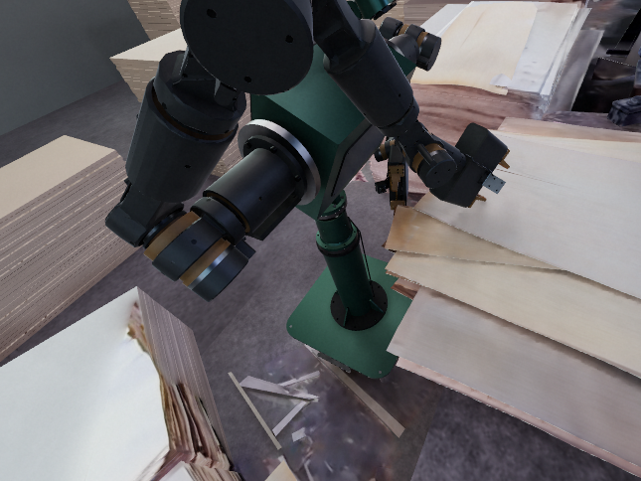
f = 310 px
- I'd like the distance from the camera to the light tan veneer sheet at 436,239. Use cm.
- Somewhere near 60.9 centimetres.
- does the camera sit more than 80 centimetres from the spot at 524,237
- no
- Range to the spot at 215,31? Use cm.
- 16.8 centimetres.
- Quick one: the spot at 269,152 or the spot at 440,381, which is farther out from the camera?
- The spot at 269,152 is more distant.
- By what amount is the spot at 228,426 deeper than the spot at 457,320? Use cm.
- That's about 88.5 centimetres.
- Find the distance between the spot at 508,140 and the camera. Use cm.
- Roughly 79.9 centimetres.
